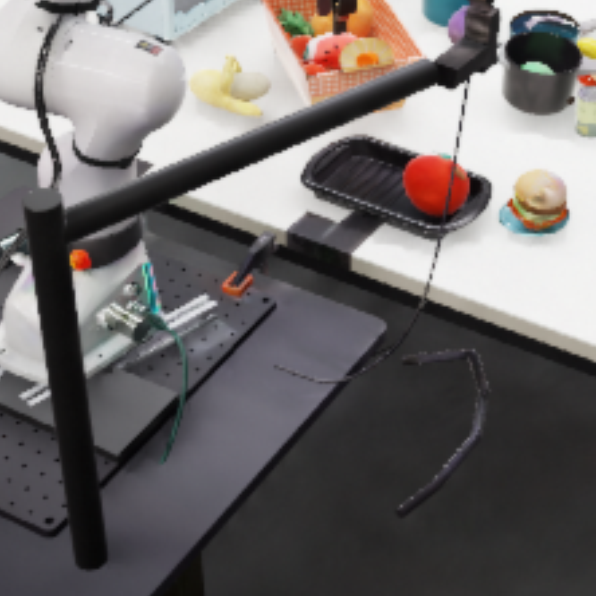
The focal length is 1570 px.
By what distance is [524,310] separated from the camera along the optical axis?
193.4 cm

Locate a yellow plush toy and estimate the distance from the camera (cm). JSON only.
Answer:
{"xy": [216, 92], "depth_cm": 227.4}

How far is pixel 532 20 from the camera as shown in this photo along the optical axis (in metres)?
2.41

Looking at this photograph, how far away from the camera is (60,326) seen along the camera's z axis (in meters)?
1.48

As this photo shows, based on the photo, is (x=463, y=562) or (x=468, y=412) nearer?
(x=463, y=562)

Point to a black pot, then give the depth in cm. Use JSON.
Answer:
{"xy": [514, 52], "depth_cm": 229.5}

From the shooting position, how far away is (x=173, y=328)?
1.93 metres

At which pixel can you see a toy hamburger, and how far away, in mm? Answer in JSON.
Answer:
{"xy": [532, 205], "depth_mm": 2026}

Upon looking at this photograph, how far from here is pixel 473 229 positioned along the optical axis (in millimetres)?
2064

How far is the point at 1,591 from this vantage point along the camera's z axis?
1.67 metres

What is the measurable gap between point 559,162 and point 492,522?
768 millimetres

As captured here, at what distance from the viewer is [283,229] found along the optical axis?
6.806 ft

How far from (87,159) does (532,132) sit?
2.496 ft

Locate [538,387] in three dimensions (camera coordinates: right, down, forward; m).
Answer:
(0.452, 0.169, 2.949)

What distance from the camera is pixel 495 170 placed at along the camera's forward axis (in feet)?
7.12

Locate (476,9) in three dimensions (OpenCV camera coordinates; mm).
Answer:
(192, -311, 1668)

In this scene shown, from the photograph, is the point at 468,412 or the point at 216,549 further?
the point at 468,412

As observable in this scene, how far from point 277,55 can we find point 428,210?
489mm

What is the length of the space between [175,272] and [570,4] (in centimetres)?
89.8

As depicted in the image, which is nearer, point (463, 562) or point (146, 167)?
point (146, 167)
